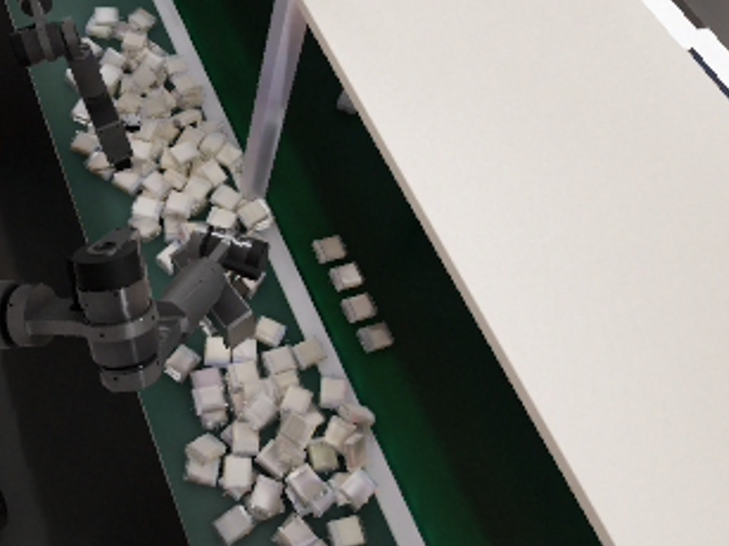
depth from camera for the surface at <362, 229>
5.3 ft
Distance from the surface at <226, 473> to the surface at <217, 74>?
2.8 ft
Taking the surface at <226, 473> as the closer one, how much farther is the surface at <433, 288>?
1.0 ft
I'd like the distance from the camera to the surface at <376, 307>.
5.1 ft
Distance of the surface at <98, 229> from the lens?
4.9 ft
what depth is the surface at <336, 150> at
5.6 ft
